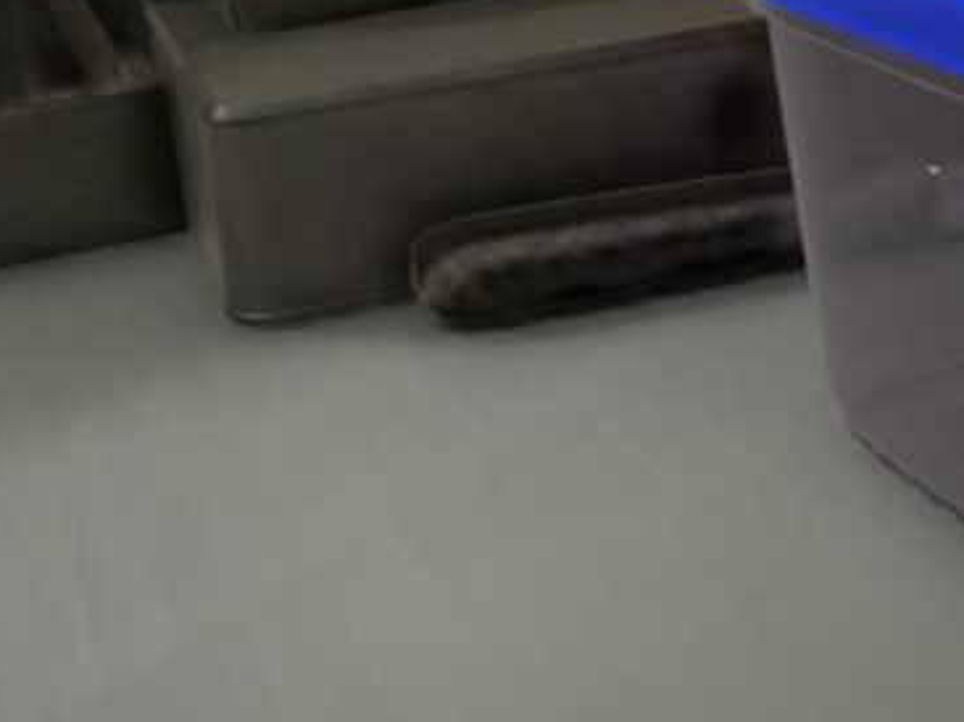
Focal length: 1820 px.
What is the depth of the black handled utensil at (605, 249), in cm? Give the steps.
True span ≈ 1.9 cm
Edges: (596, 195), (613, 291)
Span in the image = √((613 − 596)² + (291 − 195)²) = 97 px
Depth = focal length × true span ÷ span in the image = 1820 × 1.9 ÷ 97 = 35.6 cm
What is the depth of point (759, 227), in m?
0.35
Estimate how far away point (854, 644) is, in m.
0.24
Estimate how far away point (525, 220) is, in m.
0.34
